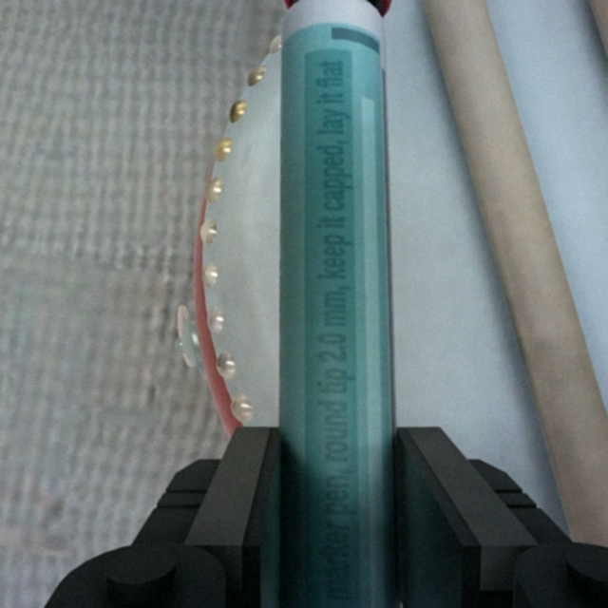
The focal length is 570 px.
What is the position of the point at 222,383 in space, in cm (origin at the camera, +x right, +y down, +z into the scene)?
(-2.4, 2.4, 16.9)

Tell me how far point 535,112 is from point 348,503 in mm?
136

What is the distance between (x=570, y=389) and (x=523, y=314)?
2.1 centimetres

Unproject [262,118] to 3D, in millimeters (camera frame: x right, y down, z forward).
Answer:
(-12, -53, 163)

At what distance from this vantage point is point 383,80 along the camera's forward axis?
3.41 inches

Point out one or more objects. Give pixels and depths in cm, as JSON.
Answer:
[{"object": "red-capped marker", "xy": [346, 328], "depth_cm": 7.6}, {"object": "wooden drumstick", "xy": [495, 134], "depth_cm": 14.5}]

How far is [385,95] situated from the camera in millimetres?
87

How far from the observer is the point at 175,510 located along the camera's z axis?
6.4 centimetres

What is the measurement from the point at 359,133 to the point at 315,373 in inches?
1.37

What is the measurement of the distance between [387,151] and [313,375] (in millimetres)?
36

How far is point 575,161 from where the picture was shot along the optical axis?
6.37 inches

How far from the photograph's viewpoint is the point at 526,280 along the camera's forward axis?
140mm

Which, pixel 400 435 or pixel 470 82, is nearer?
pixel 400 435

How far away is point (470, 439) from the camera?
0.488ft

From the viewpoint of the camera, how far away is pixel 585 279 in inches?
6.16

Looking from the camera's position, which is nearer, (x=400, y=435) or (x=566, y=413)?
(x=400, y=435)

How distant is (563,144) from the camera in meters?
0.16

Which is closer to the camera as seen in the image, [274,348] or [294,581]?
[294,581]
